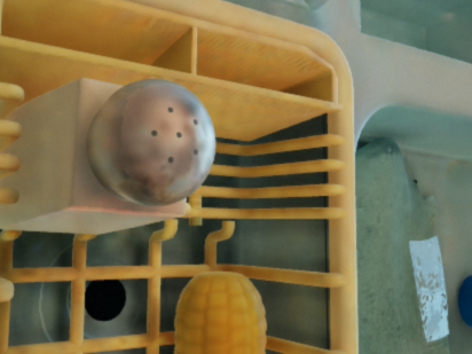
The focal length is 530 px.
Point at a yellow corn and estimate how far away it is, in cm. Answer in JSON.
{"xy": [222, 338], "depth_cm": 17.2}
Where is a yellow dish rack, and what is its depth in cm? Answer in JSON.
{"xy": [212, 52], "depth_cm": 16.7}
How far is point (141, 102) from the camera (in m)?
0.100
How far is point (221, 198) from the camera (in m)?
0.224
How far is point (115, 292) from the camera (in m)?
0.226
